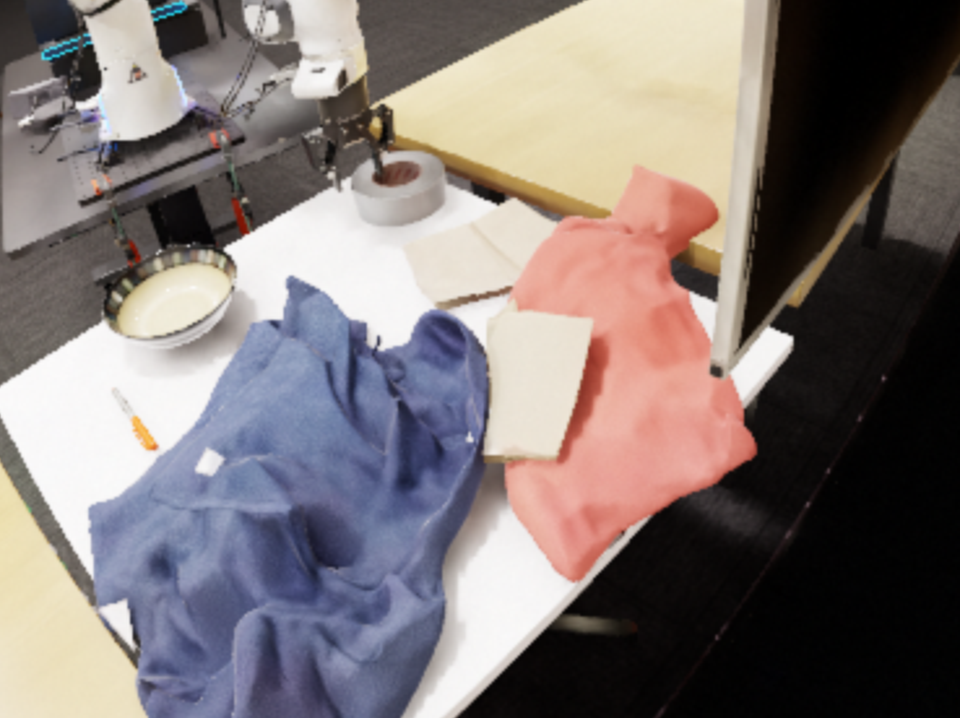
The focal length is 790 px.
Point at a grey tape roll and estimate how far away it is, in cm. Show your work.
Pixel: (396, 199)
Edge pixels: (351, 188), (446, 188)
Size in pixels = 446 − 351 = 95 px
Actual size ≈ 14.5 cm
Distance = focal length × actual size / size in pixels = 790 × 14.5 / 95 = 120.6 cm
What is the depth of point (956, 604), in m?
1.279
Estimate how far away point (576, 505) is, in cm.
70.6
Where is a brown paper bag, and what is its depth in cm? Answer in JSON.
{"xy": [532, 396], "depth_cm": 78.7}
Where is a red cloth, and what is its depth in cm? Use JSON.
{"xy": [646, 347], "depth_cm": 85.2}
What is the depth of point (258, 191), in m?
2.659
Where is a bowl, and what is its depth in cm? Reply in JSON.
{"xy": [193, 300], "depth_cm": 102.3}
